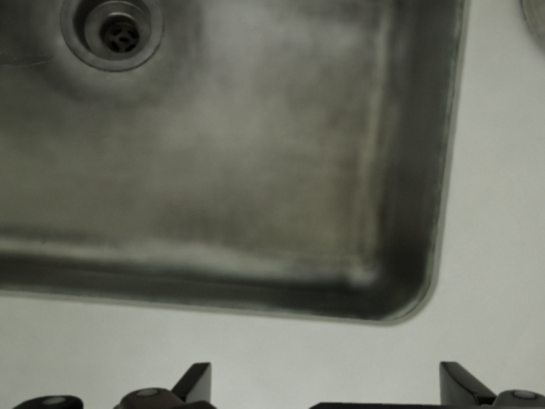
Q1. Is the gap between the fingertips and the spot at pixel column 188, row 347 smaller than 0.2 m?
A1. no

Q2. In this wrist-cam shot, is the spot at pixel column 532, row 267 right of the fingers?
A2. yes

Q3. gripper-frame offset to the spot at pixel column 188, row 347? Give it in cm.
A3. left: 10.3 cm; down: 3.6 cm; forward: 23.6 cm

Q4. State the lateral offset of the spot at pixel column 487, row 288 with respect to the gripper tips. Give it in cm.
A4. right: 17.9 cm

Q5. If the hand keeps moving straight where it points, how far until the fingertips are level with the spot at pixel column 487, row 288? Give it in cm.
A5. 28.1 cm

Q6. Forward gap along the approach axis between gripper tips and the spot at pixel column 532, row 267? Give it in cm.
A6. 28.7 cm

